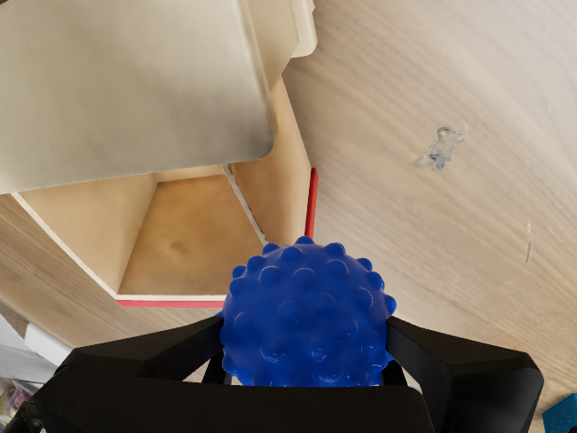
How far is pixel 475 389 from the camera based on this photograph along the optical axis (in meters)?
0.071

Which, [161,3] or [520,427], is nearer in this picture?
[520,427]

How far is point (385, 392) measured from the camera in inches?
2.68

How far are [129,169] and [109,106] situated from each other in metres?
0.022

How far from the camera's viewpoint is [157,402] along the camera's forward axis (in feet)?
0.223

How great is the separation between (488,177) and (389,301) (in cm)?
15.4

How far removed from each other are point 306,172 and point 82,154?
14.3cm

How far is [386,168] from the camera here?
0.845 ft

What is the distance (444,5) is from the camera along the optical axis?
192 mm

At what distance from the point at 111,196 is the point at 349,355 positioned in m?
0.176

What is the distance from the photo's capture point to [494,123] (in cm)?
22.6

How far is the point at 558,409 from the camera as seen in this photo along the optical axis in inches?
15.66

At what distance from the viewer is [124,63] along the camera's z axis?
110 mm

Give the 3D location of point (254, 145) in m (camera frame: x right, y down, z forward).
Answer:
(-0.010, -0.020, 0.120)

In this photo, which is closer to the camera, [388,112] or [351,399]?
[351,399]

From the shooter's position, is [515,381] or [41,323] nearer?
[515,381]

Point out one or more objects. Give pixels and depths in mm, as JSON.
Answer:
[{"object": "blue spiky ball", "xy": [312, 336], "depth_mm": 115}]

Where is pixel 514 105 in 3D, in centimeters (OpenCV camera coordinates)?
(12.7, -6.2, 21.7)
